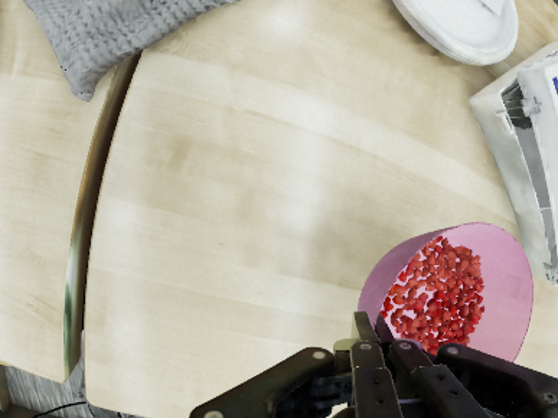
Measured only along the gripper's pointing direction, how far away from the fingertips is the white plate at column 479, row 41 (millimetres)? 105 mm
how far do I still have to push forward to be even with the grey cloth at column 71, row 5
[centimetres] 0.6 cm
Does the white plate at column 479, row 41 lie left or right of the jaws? right
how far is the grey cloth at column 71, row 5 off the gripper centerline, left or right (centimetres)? left by 18.5 cm
